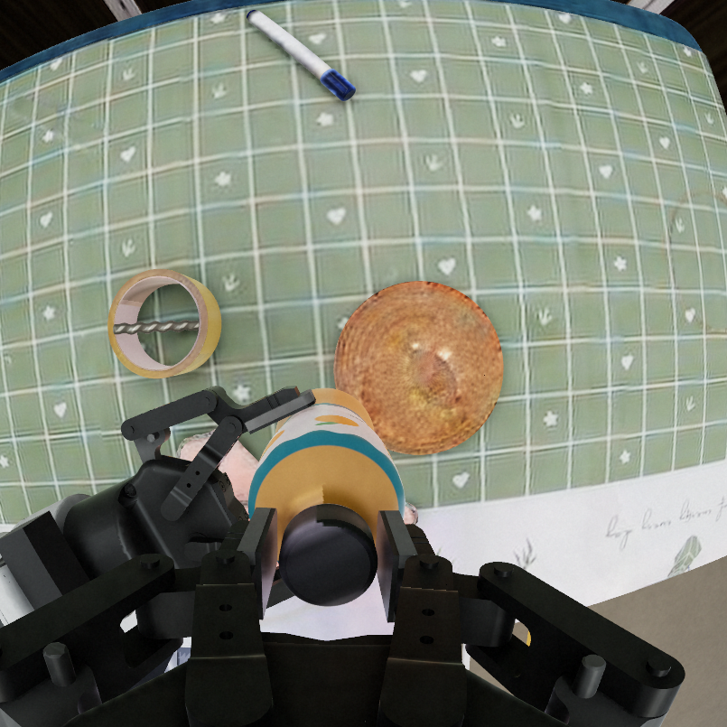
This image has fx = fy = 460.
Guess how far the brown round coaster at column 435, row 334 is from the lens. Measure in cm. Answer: I'd estimate 40.5 cm.
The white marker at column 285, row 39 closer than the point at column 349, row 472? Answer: No.
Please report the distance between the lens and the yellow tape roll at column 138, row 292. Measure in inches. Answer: The depth is 14.4 in.
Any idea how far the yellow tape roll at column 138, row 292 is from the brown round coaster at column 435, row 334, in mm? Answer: approx 263 mm
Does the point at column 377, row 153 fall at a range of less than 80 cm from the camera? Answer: Yes.
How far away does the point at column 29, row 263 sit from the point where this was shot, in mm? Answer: That's 380 mm.
